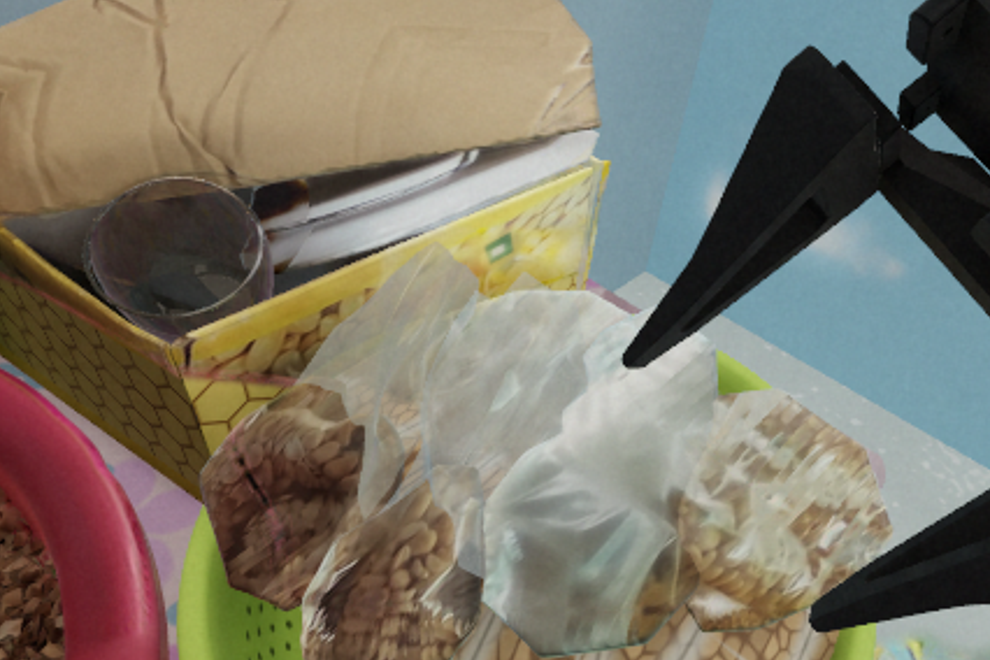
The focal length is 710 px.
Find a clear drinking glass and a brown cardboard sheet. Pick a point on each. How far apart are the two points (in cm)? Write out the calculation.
Clear drinking glass: pixel (207, 231), depth ≈ 41.7 cm
Brown cardboard sheet: pixel (382, 33), depth ≈ 45.6 cm
Gap in the image plane ≈ 16.4 cm
Depth gap = 45.6 - 41.7 = 3.9 cm
Distance = sqrt(gap in the image plane^2 + depth gap^2) = sqrt(16.4^2 + 3.9^2) = 16.9 cm
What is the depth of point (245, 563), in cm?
28.9
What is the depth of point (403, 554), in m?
0.264
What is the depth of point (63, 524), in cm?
23.9
